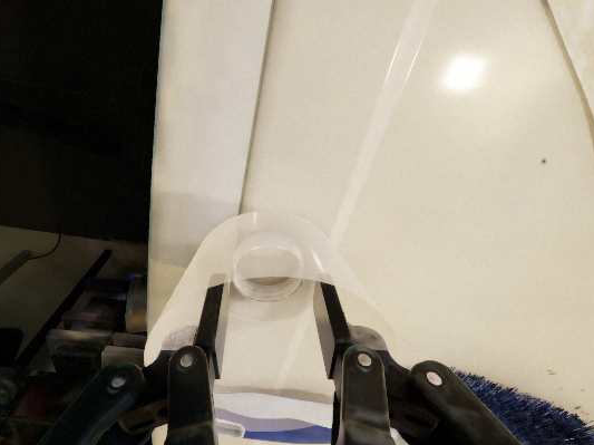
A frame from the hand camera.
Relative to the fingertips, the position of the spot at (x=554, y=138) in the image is higher.
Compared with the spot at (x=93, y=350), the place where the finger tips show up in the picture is higher.
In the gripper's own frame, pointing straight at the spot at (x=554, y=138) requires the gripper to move up.
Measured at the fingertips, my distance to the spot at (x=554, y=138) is 130 mm.
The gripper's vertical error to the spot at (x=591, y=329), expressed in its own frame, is 49 mm down.
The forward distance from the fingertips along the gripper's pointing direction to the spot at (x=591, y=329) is 13 mm.
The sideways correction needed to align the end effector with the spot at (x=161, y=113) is 43 mm left.
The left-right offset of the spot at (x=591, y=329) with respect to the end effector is 195 mm right.
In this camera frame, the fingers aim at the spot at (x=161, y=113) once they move up.
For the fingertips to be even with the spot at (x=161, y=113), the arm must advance 17 mm.
